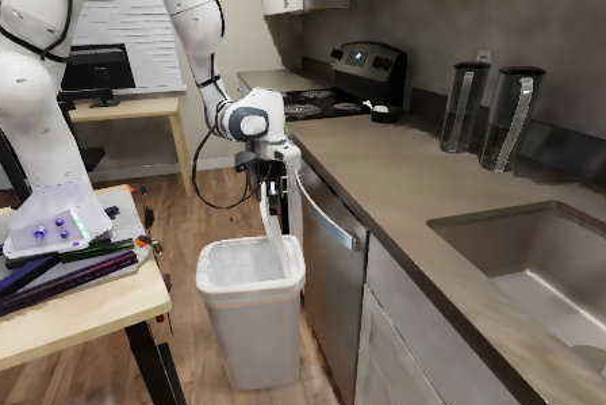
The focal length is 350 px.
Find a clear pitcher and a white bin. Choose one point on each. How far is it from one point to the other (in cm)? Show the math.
Clear pitcher: pixel (516, 81), depth: about 87.7 cm
White bin: pixel (245, 314), depth: about 120.8 cm
Difference in the image plane: about 98.0 cm
Depth difference = 120.8 - 87.7 = 33.1 cm
Distance = sqrt(difference in the image plane^2 + depth difference^2) = sqrt(98.0^2 + 33.1^2) = 103.4 cm
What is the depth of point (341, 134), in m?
1.387
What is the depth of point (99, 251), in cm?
80.4
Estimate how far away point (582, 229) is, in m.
0.810
